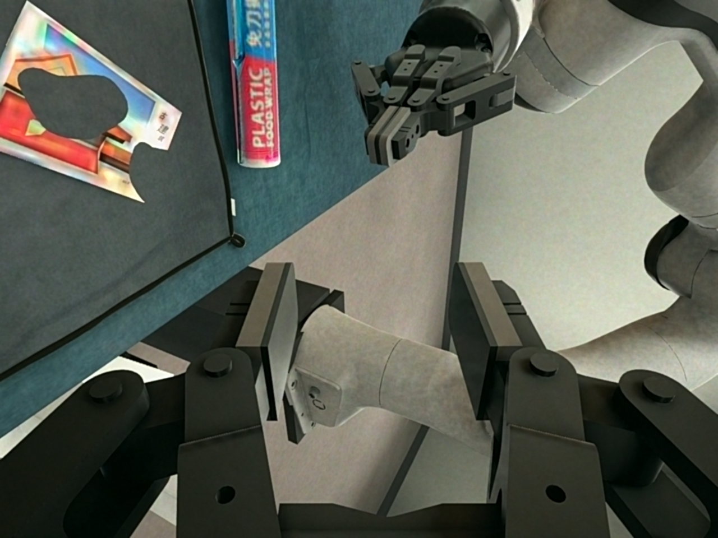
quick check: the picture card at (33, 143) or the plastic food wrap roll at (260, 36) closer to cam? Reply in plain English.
The picture card sits closer.

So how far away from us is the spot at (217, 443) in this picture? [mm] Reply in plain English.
I'd say 67mm.

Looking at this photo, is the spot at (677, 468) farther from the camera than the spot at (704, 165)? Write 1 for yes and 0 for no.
0

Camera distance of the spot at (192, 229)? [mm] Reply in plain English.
The spot at (192, 229) sits about 469mm away.

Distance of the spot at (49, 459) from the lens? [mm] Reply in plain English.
Close to 70mm.

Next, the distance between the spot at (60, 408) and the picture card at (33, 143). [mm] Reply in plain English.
Best guess: 316mm.

